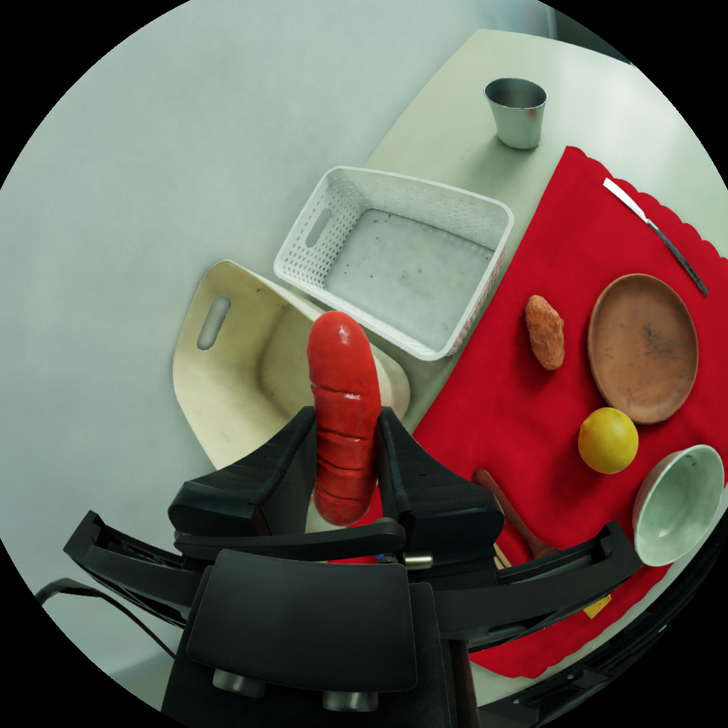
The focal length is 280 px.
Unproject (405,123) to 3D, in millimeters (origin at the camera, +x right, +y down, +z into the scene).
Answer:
(66, -380, 319)

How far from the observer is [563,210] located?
0.700ft

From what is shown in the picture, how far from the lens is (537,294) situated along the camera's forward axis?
9.31 inches

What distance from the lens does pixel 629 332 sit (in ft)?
0.61

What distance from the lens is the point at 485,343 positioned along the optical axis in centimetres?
24.7

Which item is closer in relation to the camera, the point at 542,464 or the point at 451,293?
the point at 542,464

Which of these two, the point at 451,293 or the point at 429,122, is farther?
the point at 429,122

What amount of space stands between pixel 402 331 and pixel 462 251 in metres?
0.11

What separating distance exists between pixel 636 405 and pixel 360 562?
360 mm

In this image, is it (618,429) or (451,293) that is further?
(451,293)

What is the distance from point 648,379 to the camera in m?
0.17

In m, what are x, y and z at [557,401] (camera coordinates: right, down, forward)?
(0.188, 0.036, 0.223)

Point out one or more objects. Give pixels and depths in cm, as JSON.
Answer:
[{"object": "light green bowl", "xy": [649, 485], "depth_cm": 13.7}, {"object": "yellow lemon", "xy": [599, 446], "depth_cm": 16.4}, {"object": "red sausage", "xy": [334, 488], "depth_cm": 10.2}, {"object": "brown plate", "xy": [629, 332], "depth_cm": 18.5}, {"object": "white basket", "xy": [424, 300], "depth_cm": 29.4}, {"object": "silver metal cup", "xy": [521, 111], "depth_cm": 17.6}]

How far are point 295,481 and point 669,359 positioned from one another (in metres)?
0.34

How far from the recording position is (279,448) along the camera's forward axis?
3.16 inches

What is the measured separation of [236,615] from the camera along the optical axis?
0.057 ft

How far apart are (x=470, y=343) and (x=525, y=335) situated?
2.32 inches

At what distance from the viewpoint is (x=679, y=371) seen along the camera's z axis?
151 millimetres
